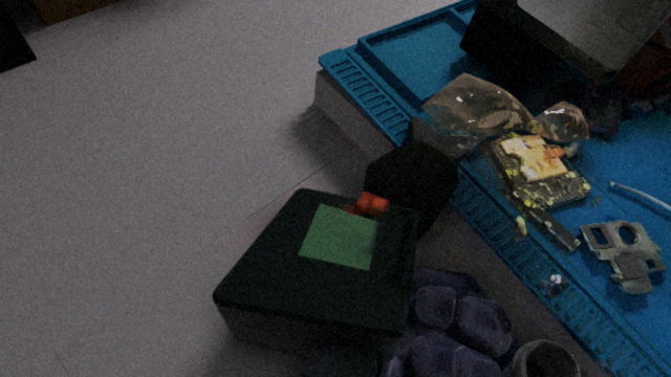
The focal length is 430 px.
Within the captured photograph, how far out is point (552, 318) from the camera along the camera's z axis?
0.240 m

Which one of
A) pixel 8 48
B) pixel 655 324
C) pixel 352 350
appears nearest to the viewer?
pixel 352 350

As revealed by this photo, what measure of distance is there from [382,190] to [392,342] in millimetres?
87

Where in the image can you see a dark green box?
(317, 252)

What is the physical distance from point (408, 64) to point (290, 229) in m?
0.170

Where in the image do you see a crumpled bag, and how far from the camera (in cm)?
(491, 111), 26.9 cm

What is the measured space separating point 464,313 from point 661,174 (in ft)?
0.591

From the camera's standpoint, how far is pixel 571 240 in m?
0.241

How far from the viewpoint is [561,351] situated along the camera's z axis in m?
0.207

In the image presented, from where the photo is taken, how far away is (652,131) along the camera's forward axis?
307 mm

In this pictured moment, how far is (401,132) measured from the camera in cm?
27.5

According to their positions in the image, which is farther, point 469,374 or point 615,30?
point 615,30

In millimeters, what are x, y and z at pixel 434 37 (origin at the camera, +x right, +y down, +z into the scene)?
(78, -120, 338)

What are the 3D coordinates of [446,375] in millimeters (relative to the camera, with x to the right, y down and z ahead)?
(52, 88, 201)

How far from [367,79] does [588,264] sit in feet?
0.584

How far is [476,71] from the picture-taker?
0.308 meters

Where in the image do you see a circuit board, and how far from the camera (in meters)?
(552,176), 0.262 meters

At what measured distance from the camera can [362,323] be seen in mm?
182

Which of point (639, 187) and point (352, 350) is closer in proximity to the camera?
point (352, 350)

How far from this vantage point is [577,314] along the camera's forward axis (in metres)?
0.221

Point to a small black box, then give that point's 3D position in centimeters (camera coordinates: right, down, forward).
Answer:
[525, 58], at (12.6, -8.6, 28.3)
